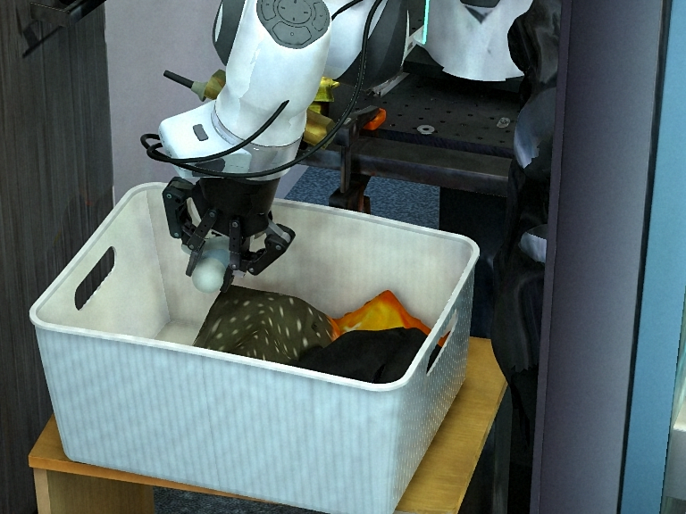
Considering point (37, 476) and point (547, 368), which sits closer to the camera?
point (547, 368)

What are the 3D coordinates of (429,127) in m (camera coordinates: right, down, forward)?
(0.096, -0.145, 2.320)

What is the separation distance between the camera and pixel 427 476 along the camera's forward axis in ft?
6.792

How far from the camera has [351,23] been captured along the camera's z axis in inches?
76.90

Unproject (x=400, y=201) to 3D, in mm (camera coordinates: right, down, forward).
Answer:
(107, -104, 3857)

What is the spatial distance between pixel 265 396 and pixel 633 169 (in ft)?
2.762

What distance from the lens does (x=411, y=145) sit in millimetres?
2314

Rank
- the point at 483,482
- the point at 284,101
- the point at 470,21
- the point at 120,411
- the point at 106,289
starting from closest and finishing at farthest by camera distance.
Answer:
the point at 284,101 < the point at 120,411 < the point at 106,289 < the point at 470,21 < the point at 483,482

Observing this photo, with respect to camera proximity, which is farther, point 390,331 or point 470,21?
point 470,21

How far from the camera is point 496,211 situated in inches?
92.33

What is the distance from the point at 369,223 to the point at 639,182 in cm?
100.3

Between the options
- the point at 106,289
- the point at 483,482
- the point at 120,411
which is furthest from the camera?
the point at 483,482

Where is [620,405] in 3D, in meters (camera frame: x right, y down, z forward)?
(0.167, 0.090, 1.251)

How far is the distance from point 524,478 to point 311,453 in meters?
0.952

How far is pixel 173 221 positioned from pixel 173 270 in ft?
0.689

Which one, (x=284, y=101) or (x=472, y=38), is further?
(x=472, y=38)

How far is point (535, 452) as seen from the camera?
4.366 feet

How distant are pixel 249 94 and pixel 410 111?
0.493m

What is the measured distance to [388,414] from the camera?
192.6 centimetres

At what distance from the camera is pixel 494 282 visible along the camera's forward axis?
1.966 m

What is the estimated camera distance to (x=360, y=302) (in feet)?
7.249

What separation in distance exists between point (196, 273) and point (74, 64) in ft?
1.612

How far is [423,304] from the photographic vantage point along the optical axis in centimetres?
218.3
